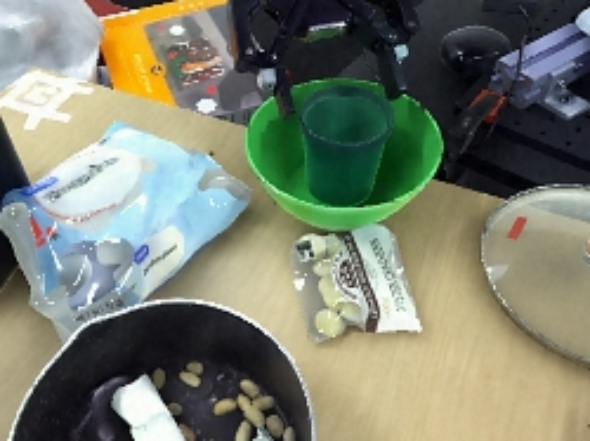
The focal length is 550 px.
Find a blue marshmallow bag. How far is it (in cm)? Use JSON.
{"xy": [83, 260], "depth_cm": 39.4}
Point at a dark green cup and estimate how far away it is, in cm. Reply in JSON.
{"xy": [341, 116], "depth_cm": 48.0}
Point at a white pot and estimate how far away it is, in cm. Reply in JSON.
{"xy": [86, 432], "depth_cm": 36.9}
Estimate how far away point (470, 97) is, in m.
0.592
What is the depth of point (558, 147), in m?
0.536
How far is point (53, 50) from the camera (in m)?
0.842
